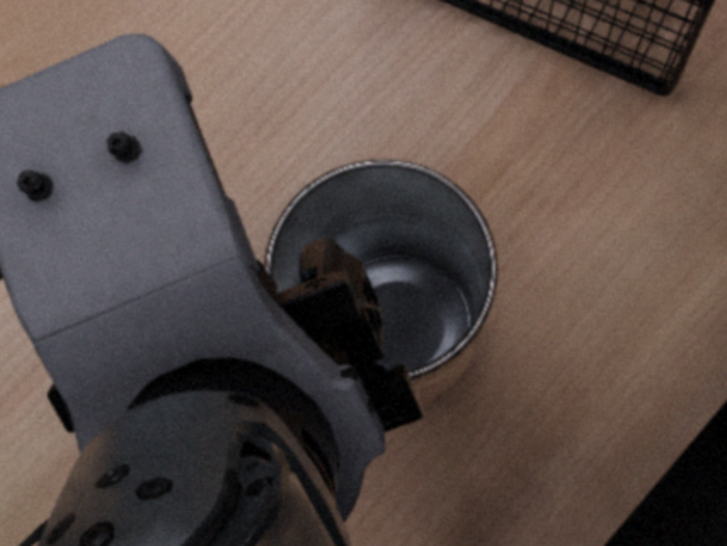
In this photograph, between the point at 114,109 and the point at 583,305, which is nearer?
the point at 114,109

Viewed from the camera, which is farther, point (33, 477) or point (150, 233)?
point (33, 477)

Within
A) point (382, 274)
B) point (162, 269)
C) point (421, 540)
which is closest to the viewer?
point (162, 269)

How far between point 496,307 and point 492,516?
8.4 cm

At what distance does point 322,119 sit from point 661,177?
0.145 meters

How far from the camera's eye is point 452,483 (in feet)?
1.426

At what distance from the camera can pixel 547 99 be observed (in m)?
0.477

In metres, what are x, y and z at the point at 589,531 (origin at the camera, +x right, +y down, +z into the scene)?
(0.088, 0.100, 0.424)

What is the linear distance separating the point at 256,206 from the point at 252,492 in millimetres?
300

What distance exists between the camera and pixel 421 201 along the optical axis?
40.9 centimetres

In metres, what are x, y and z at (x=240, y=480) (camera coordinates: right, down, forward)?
(-0.021, 0.035, 0.189)

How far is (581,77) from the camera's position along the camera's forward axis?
1.569 feet

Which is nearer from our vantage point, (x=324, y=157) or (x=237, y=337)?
(x=237, y=337)

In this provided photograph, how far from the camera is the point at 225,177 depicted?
0.480 m

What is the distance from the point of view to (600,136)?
1.542 feet

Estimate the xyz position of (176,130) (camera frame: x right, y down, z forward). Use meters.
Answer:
(-0.038, -0.029, 0.238)

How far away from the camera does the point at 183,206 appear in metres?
0.235

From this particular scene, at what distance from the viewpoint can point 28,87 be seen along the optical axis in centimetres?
24.5

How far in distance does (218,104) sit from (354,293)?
0.231 metres

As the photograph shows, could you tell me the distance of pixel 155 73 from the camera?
241 mm

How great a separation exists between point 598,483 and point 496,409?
50 millimetres

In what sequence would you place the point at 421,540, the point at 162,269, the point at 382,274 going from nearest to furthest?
the point at 162,269
the point at 421,540
the point at 382,274

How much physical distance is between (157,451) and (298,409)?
0.163 feet
